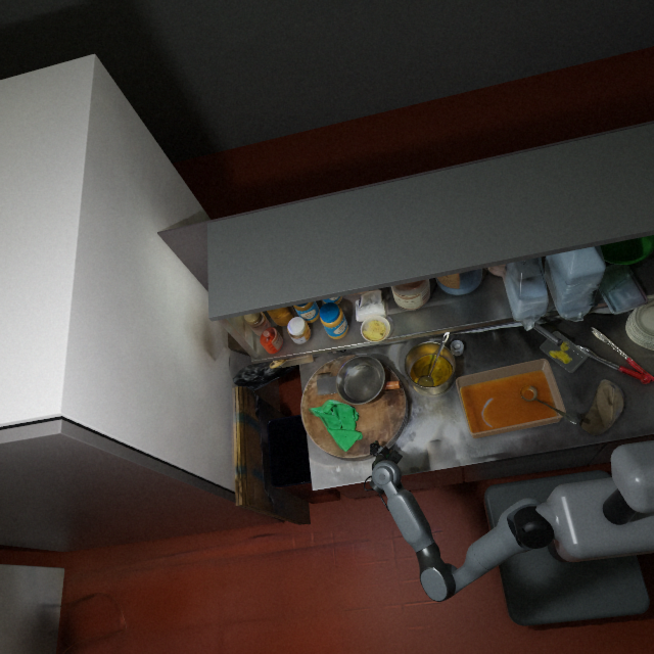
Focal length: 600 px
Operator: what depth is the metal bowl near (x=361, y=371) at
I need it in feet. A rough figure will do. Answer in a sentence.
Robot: I'd estimate 8 feet.
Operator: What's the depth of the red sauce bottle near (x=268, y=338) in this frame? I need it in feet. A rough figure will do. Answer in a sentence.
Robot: It's about 7 feet away.
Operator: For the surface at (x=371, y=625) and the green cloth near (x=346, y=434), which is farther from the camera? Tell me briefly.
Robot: Farther: the surface at (x=371, y=625)
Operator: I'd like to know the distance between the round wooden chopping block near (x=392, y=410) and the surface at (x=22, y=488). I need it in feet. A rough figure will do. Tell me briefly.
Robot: ~4 feet
